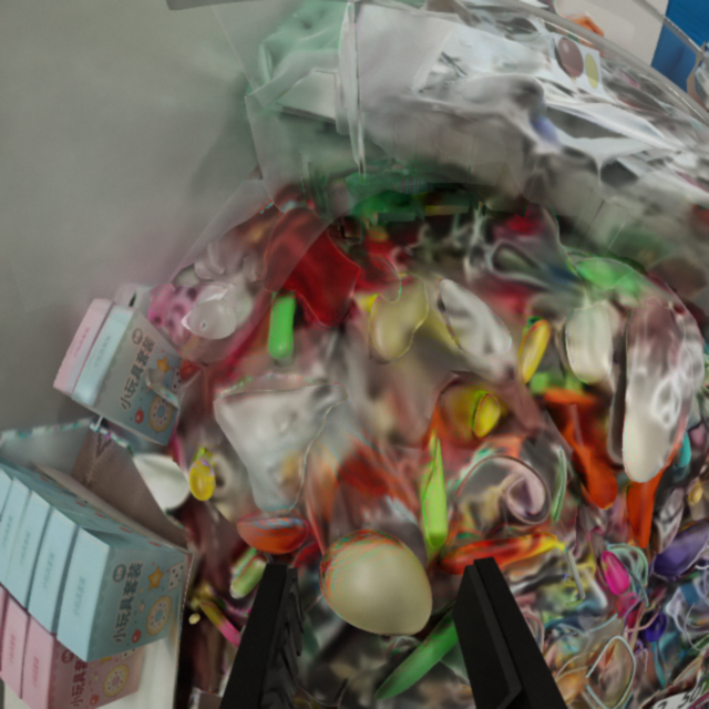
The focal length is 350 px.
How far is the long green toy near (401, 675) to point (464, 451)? ~0.109 m.
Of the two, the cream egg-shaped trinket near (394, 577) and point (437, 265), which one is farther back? Point (437, 265).
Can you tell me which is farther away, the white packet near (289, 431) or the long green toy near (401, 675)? The white packet.
